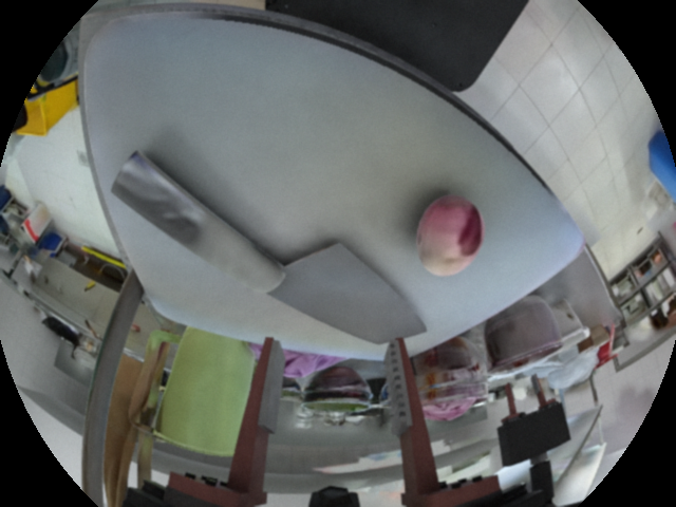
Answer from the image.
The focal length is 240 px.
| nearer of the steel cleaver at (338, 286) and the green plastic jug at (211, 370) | steel cleaver |
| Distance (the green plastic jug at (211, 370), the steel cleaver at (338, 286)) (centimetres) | 27.7 |
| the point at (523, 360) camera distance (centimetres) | 28.6 |
